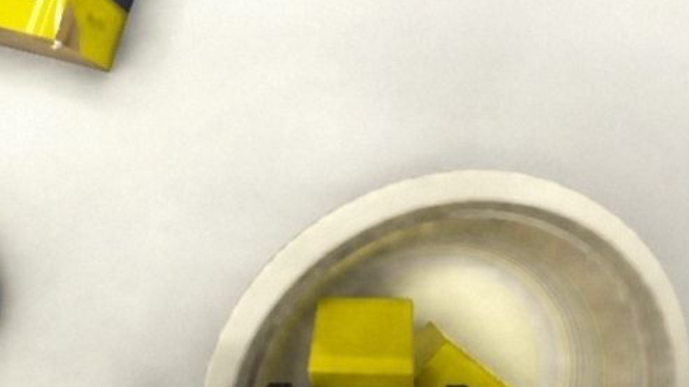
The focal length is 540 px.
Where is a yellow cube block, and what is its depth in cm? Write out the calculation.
Pixel: (351, 384)
Edges: (309, 357), (413, 357)
Apparent size = 413 - 309 = 104 px
Actual size ≈ 2.8 cm
Distance from the camera = focal length · actual size / apparent size = 540 · 2.8 / 104 = 14.5 cm
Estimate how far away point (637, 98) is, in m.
0.217
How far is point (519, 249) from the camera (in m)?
0.183
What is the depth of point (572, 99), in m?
0.212
